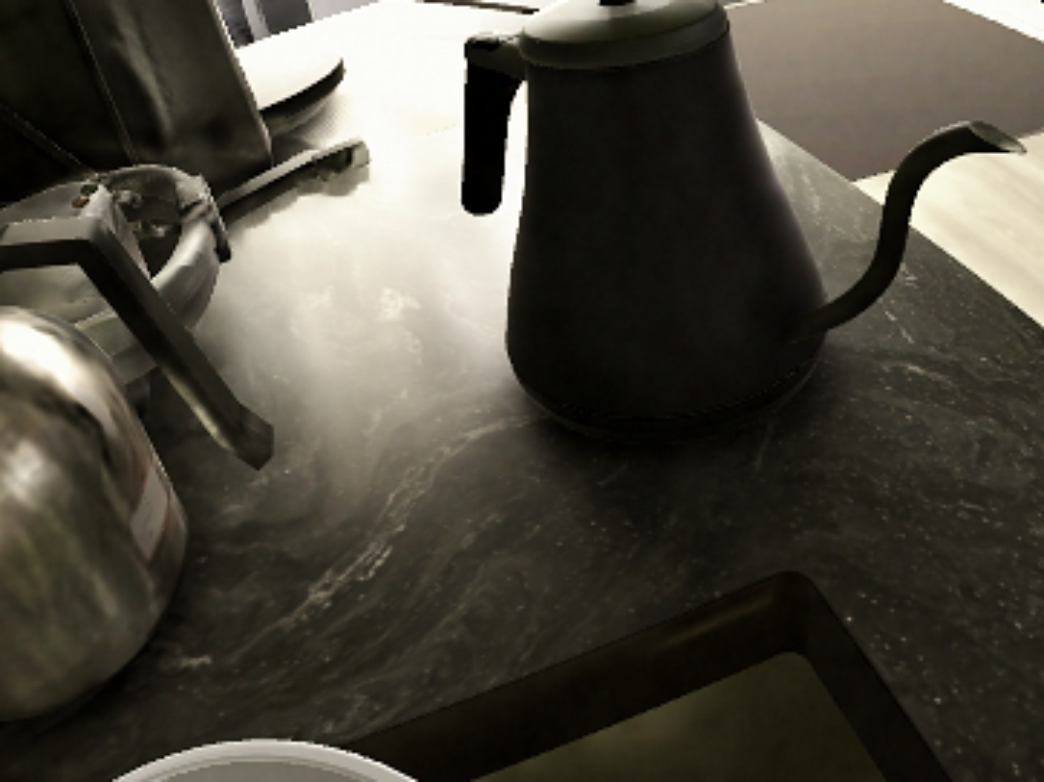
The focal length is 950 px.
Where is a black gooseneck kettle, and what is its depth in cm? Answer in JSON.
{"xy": [670, 180], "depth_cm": 33.9}
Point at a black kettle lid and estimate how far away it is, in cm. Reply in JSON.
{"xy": [630, 36], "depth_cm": 30.9}
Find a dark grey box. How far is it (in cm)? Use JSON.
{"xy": [160, 64], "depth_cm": 59.8}
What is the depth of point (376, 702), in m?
0.328
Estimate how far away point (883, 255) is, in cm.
32.5
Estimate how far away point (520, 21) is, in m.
0.897
